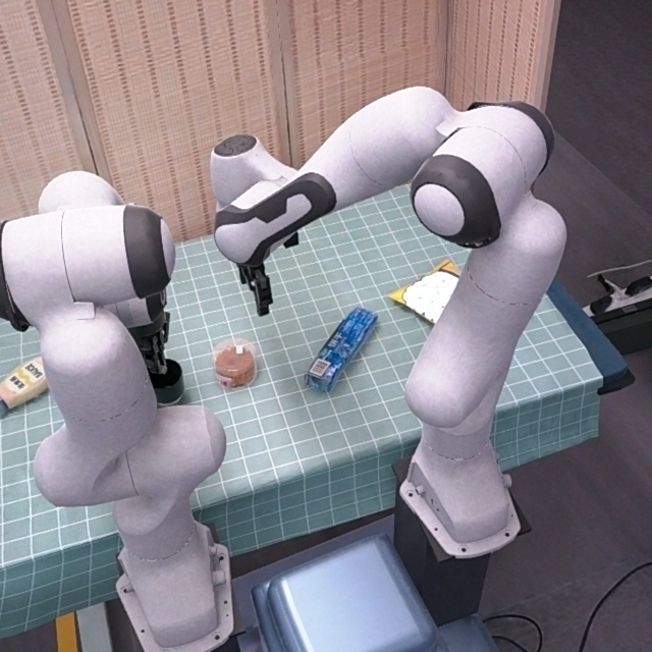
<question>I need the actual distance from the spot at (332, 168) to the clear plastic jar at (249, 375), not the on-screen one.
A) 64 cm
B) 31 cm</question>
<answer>A) 64 cm</answer>
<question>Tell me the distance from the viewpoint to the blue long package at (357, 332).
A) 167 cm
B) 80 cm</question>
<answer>A) 167 cm</answer>
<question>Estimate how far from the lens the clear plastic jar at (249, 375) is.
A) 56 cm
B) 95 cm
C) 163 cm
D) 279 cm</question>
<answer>C) 163 cm</answer>
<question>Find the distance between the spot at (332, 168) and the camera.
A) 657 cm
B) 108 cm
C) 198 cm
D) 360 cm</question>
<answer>B) 108 cm</answer>
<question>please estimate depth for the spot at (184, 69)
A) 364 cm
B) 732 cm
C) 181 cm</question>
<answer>C) 181 cm</answer>
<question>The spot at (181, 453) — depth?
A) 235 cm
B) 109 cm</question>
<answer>B) 109 cm</answer>
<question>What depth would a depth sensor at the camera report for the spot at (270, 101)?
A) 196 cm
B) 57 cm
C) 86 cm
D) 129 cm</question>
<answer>A) 196 cm</answer>
